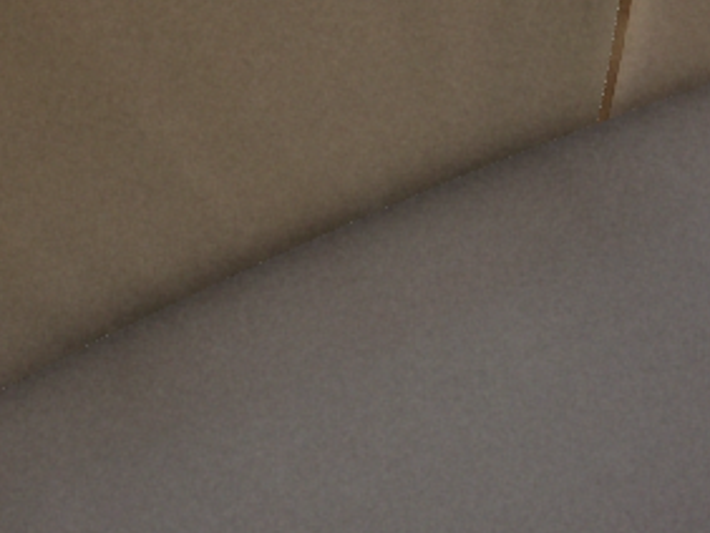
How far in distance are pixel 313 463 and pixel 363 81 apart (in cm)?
9.4

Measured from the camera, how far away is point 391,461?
12.6 cm

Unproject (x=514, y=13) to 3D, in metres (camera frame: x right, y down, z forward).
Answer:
(0.038, -0.061, 0.117)

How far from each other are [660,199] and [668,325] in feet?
0.132

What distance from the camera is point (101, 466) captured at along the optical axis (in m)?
0.141

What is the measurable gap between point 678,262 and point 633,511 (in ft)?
0.227

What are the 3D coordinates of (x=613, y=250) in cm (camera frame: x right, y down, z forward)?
(7.1, -0.5, 13.8)

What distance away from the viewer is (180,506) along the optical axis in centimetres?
13.1

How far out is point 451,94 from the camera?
0.440ft

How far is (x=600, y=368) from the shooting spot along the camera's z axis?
124 mm

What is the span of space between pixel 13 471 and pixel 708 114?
26.3cm

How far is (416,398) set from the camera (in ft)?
0.432

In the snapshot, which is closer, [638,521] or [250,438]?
[638,521]

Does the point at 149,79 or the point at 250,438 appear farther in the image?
the point at 250,438

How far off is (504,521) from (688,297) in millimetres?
77

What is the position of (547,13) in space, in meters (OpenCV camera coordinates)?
(0.047, -0.064, 0.119)

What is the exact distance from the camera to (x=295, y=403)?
0.138 m

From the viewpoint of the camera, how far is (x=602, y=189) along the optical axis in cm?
14.7

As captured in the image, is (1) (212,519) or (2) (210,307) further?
(2) (210,307)

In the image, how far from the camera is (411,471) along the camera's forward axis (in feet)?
0.405
